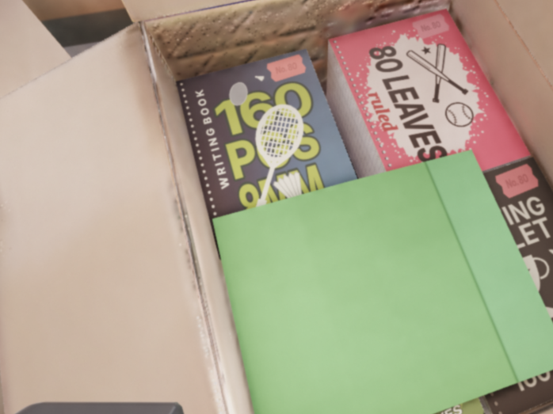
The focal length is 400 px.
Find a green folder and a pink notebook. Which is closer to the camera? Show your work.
Green folder: pixel (407, 300), depth ≈ 34.4 cm
Pink notebook: pixel (444, 104), depth ≈ 42.0 cm
Compare the depths: 34.4 < 42.0
Closer: green folder
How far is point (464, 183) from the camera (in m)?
0.39
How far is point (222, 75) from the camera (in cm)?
42.7
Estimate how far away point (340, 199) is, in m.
0.37
